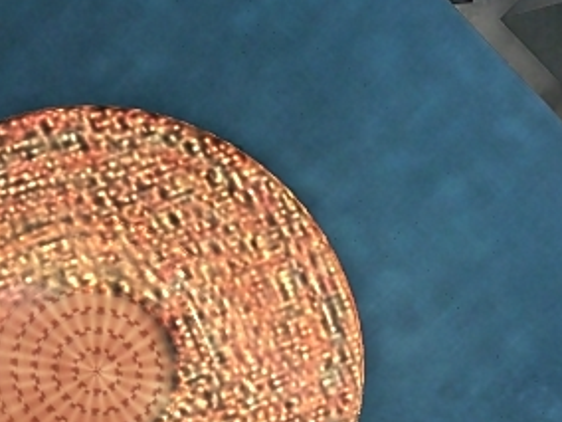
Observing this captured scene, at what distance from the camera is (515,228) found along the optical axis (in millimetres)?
276

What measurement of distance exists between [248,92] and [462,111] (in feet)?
0.20

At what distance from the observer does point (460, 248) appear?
0.913 ft

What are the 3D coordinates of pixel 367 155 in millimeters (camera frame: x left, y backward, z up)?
(-24, -276, 16)

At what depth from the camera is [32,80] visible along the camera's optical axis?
279 mm

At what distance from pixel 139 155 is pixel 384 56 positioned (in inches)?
2.91

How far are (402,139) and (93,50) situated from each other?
3.55 inches

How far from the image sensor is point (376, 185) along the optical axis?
27.7cm

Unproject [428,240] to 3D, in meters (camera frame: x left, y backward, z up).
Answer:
(-0.042, -0.278, -0.009)

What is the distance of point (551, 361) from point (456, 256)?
4.2 centimetres

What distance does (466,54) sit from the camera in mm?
270

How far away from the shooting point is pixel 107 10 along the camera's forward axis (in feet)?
0.90

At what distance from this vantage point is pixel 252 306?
0.28 m

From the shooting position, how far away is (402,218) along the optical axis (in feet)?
0.91
